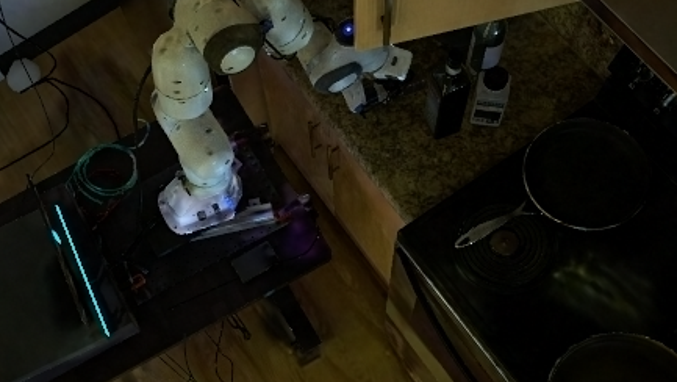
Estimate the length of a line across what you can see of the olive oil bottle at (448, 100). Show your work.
Real size ≈ 9.5 cm
Edges: (426, 97), (467, 104)
Apparent size = √((467 - 426)² + (104 - 97)²) = 42 px
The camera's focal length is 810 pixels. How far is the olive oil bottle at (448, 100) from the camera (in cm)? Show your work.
Distance from the camera = focal length · real size / apparent size = 810 · 9.5 / 42 = 183.2 cm
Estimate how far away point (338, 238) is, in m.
2.931
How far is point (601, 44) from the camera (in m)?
1.933
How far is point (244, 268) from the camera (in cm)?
206.9
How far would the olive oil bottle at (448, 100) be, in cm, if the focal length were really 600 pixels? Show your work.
Distance from the camera = focal length · real size / apparent size = 600 · 9.5 / 42 = 135.7 cm
